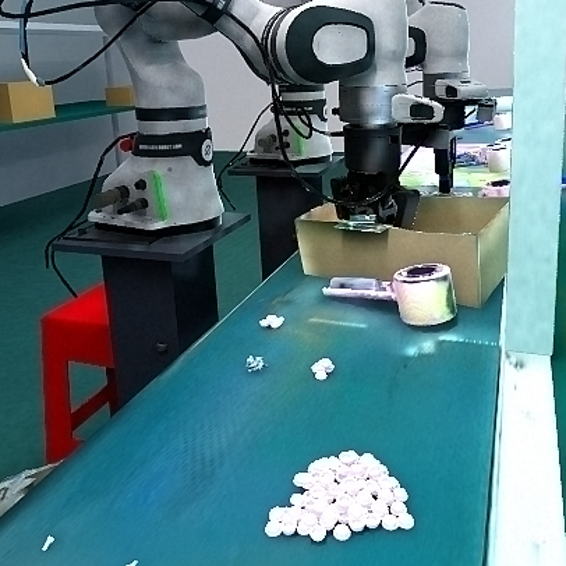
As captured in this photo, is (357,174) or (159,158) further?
(159,158)

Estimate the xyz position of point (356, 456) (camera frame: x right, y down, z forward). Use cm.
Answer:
(5.1, 11.8, 44.7)

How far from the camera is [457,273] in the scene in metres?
0.685

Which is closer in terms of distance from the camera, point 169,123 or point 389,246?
point 389,246

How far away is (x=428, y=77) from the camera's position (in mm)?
1087

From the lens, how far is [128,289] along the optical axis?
3.231 ft

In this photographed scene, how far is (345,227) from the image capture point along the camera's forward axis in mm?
723

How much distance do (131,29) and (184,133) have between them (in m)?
0.174

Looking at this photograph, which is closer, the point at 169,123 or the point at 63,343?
the point at 169,123

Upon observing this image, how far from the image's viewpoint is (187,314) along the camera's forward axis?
100.0 centimetres

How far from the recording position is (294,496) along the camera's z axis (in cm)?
40.6

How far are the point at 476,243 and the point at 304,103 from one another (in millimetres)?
856

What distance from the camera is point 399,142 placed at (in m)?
0.751

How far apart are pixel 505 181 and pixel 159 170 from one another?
58.6 cm

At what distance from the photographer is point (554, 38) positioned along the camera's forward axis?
0.472 m

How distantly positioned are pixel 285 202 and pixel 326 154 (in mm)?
162

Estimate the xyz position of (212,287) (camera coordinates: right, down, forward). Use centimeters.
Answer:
(-12.4, 0.2, 107.0)

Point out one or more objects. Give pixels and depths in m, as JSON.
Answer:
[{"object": "fan housing", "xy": [432, 306], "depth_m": 0.626}]
